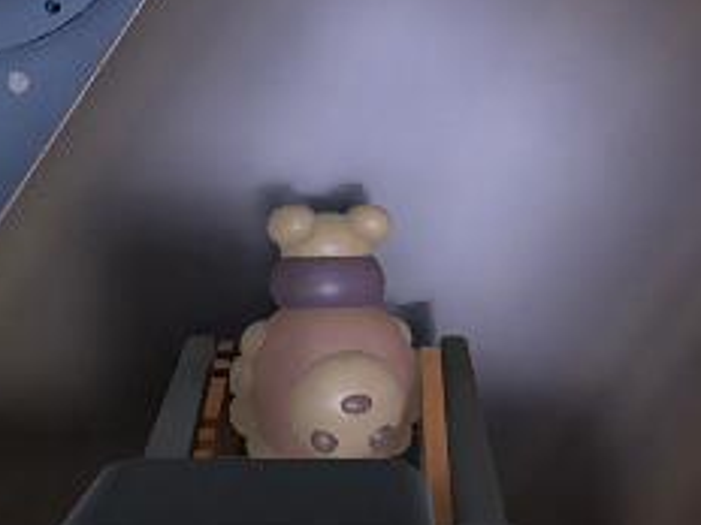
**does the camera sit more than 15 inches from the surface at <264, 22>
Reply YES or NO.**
NO.

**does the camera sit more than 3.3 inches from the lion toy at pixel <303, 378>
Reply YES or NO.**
YES.

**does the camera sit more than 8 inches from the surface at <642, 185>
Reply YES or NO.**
NO.

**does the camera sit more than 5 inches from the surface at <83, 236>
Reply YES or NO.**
YES.

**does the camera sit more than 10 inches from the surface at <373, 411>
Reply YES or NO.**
NO.

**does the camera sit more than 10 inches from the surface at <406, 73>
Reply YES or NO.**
NO.

